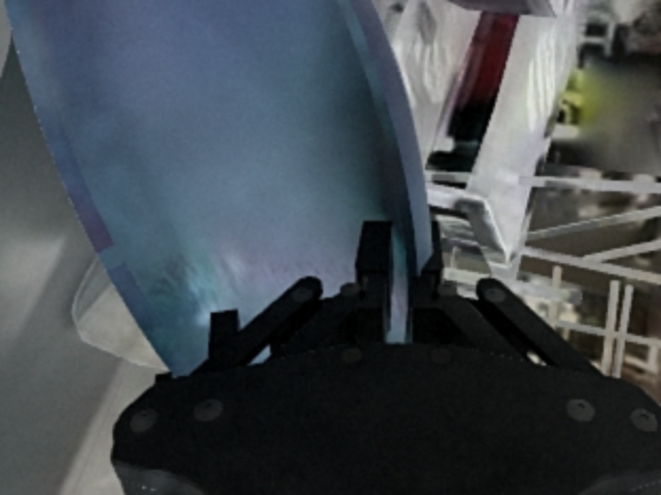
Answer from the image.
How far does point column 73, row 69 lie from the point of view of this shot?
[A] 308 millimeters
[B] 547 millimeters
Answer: [A]
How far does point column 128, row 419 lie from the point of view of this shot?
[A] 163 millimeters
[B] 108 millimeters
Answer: [B]
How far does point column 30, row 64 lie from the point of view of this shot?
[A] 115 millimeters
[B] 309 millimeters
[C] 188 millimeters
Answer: [B]
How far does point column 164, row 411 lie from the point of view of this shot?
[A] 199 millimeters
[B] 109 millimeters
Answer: [B]
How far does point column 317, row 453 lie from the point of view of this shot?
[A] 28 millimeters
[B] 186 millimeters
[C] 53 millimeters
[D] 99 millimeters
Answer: [D]
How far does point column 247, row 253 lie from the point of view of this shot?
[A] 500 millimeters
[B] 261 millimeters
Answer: [B]
